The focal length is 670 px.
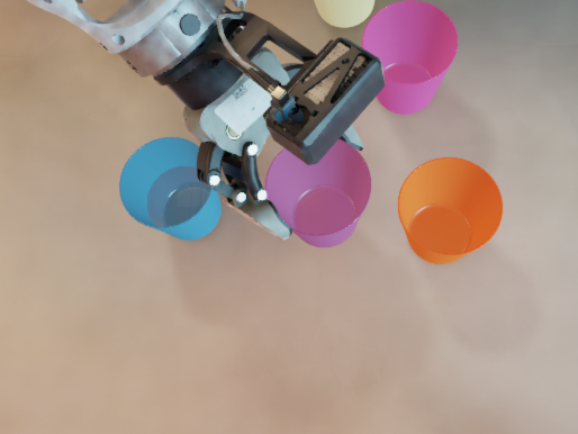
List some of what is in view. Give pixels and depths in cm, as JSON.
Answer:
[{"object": "blue plastic cup", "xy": [150, 173], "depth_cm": 58.8}, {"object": "magenta plastic cup", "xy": [389, 35], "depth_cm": 60.3}]

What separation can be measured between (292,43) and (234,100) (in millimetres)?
71

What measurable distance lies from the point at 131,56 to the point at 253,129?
9.3 cm

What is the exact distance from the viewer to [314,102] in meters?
0.36

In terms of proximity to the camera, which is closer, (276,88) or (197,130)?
(276,88)

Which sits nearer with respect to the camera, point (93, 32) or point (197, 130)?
point (93, 32)

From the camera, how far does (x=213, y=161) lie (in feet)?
1.49

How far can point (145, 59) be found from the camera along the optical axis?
1.337 feet

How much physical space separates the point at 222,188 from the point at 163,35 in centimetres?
11.6

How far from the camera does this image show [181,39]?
400 millimetres

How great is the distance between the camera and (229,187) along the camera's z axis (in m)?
0.47

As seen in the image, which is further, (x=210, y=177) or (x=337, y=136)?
(x=210, y=177)

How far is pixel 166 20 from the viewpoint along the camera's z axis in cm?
39.3

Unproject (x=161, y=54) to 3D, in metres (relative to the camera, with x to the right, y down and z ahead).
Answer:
(-0.077, -0.098, 0.403)

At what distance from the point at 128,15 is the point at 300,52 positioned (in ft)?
0.35

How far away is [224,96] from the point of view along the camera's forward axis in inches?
17.22

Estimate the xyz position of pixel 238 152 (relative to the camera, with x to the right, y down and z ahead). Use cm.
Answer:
(-3.4, -4.4, 45.3)

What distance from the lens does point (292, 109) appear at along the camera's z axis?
360 mm
